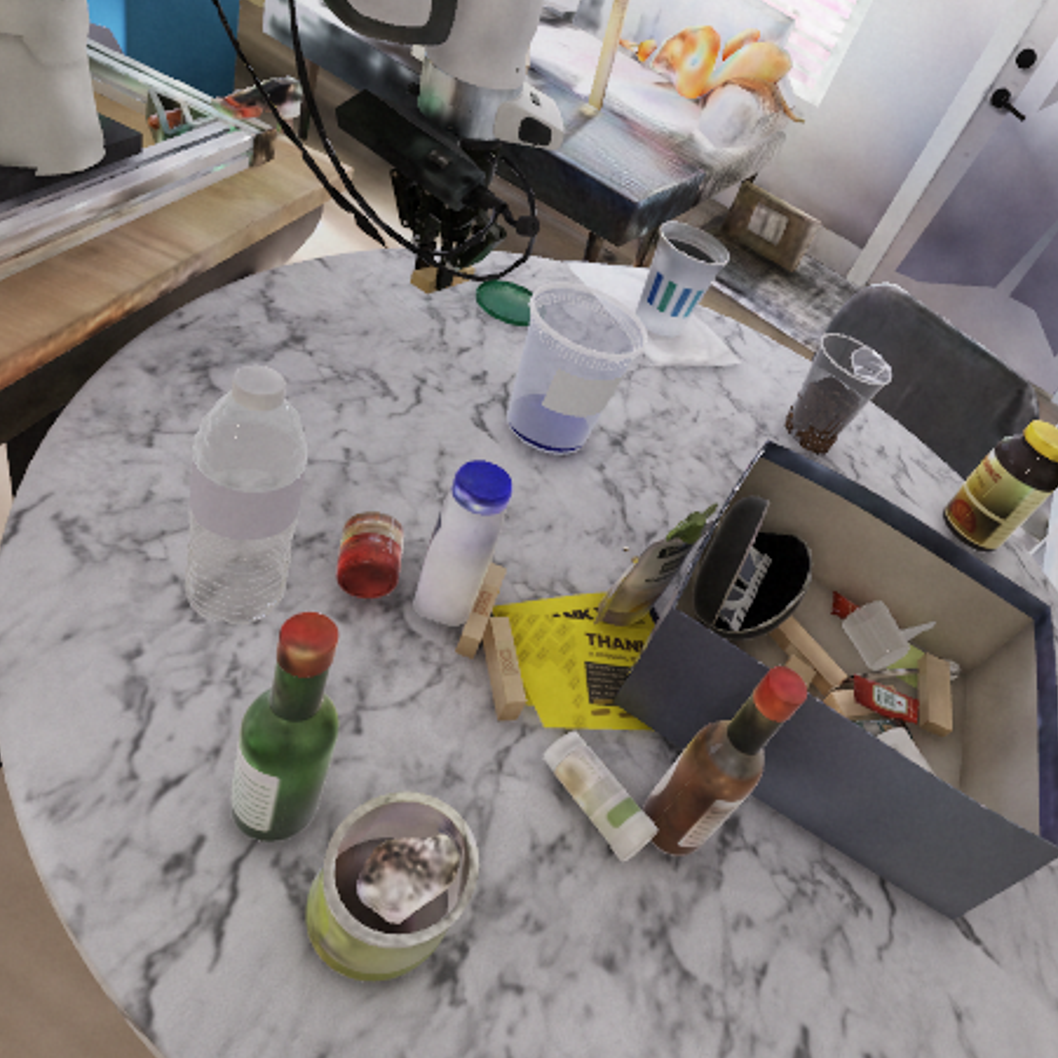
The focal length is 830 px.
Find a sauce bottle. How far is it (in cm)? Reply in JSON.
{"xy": [726, 784], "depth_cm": 51.3}
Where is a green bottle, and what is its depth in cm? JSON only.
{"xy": [270, 812], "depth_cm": 45.7}
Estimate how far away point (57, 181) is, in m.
0.701
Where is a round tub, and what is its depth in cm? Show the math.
Pixel: (374, 894)
Endpoints: (328, 845), (449, 926)
Size in pixels = sqrt((449 - 328)^2 + (926 - 845)^2) = 146 px
Actual size: about 7.6 cm
Distance from the camera = focal length * actual size / size in pixels = 830 * 7.6 / 146 = 43.2 cm
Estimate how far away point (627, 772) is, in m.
0.608
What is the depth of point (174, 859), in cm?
46.1
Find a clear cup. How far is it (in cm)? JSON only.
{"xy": [857, 383], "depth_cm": 95.7}
